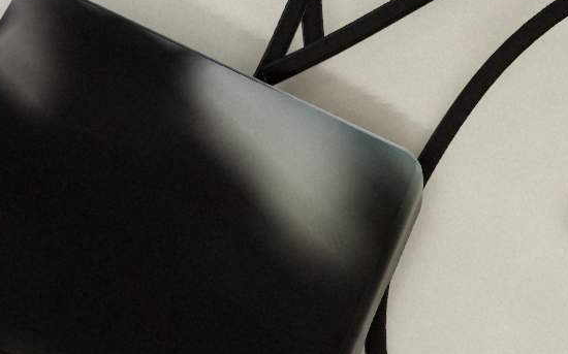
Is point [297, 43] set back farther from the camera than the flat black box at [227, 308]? Yes.
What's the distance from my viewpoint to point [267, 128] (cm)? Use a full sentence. The camera sees point [267, 128] at a depth of 23.7 cm.
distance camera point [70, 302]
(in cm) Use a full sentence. From where the picture was taken, point [70, 302] is about 22.4 cm away.
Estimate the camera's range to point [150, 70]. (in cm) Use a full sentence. The z-distance from the camera to point [150, 70] is 24.0 cm.
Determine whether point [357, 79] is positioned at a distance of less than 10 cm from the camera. No.
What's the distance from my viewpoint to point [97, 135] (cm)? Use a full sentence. The depth of point [97, 135] is 23.5 cm.
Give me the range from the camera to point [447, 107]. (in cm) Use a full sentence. Measured from the camera, point [447, 107] is 26.6 cm away.
